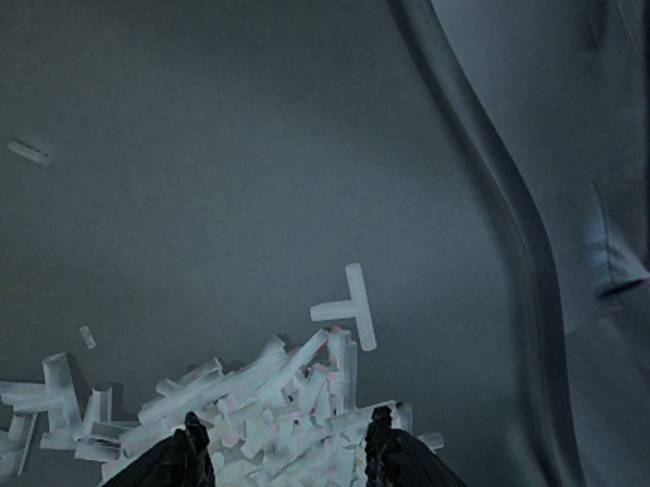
The distance separating the point at (272,384) and the small t-shape near (362,311) is roughly 2 centimeters.
The distance separating the point at (142,435) and the point at (333,426) is roughly 4 centimeters.
The distance separating the point at (250,378) and the point at (205,377) is roughly 1 centimeter.
The distance separating the point at (290,366) and the point at (127,427) is roughly 4 centimeters.
The photo places the small t-shape near (362,311) at a depth of 11 centimeters.
